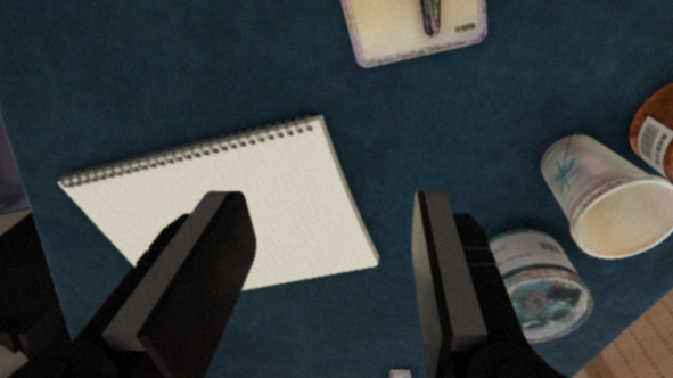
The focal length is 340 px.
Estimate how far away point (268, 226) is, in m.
0.342
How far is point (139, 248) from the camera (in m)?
0.357
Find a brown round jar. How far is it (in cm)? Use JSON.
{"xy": [649, 131], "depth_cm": 27.3}
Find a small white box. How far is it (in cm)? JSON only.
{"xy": [401, 377], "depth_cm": 49.1}
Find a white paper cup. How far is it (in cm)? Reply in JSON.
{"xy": [606, 205], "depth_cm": 29.4}
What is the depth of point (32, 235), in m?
0.562
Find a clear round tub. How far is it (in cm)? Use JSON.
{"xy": [518, 253], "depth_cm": 33.1}
